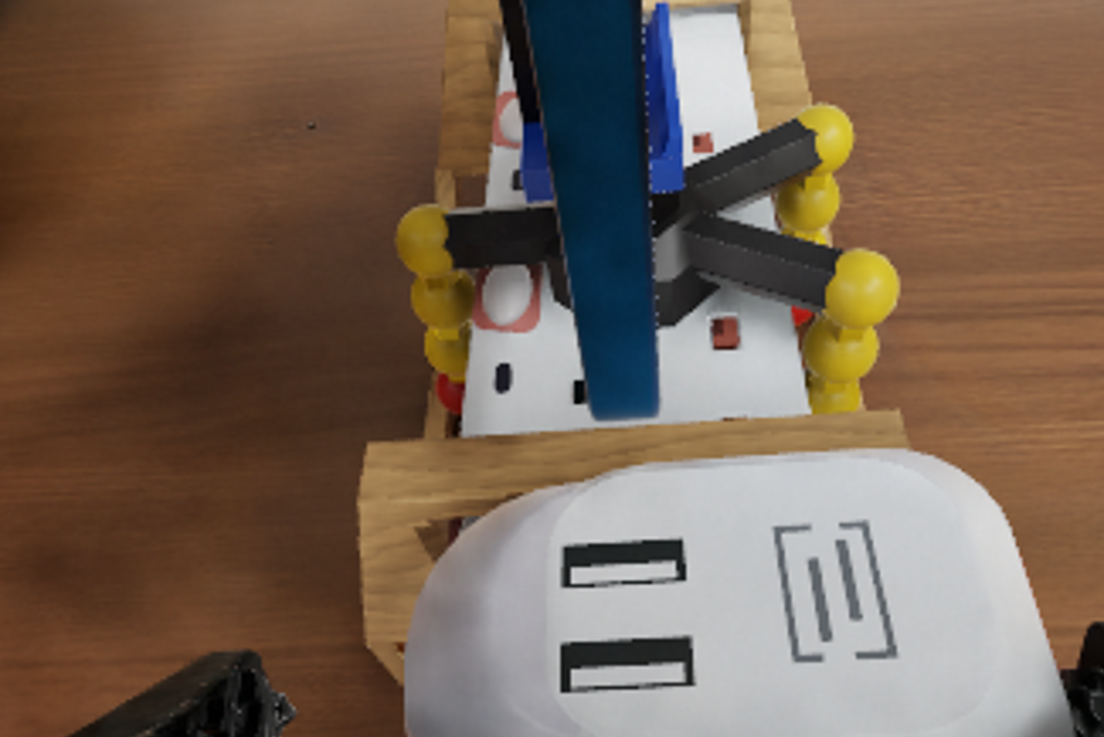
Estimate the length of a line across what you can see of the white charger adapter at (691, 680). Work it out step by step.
True size ≈ 6.7 cm
Opposite edges: (404, 691), (1056, 668)
Size in pixels = √((1056 - 404)² + (691 - 668)²) = 652 px
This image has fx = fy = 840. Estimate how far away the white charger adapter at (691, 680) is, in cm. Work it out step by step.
Depth = focal length · true size / size in pixels = 840 · 6.7 / 652 = 8.6 cm
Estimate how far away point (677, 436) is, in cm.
12.2
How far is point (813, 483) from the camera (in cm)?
9.2
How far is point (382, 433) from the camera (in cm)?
22.1
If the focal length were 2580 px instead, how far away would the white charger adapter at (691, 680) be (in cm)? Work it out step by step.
Depth = focal length · true size / size in pixels = 2580 · 6.7 / 652 = 26.5 cm
